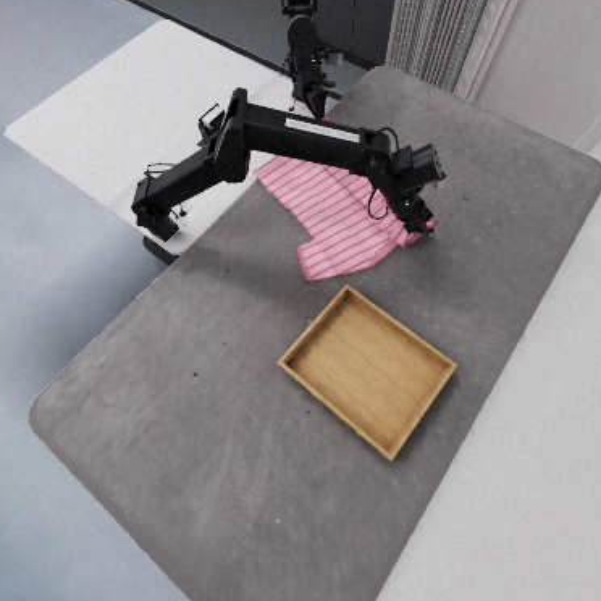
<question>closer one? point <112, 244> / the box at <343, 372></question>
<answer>The box at <343, 372>.</answer>
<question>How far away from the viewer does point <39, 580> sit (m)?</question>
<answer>Approximately 1.183 m.</answer>
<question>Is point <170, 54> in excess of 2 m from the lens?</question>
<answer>No.</answer>
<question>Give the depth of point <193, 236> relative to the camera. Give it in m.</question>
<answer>Approximately 0.812 m.</answer>
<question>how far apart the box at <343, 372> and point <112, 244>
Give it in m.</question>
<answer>Approximately 1.641 m.</answer>
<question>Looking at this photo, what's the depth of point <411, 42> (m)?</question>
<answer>Approximately 1.555 m.</answer>
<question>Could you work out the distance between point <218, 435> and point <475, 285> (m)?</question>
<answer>Approximately 0.663 m.</answer>
